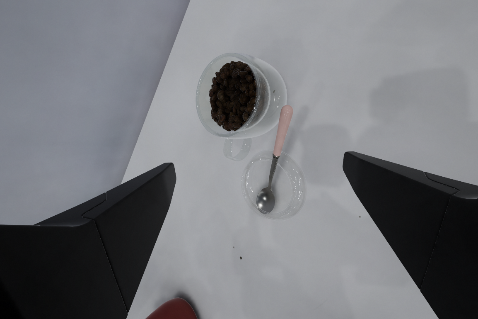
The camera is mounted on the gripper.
Right now, the spoon at column 267, row 199 is 18.9cm from the gripper tips.
Measured from the fingertips in the gripper frame, the spot at pixel column 363, row 23 lies 11.9cm right, 8.6cm up and 14.2cm forward.
Along its own axes, the gripper should go toward the spot at pixel column 25, row 52 by 29.7cm left and 5.9cm up.
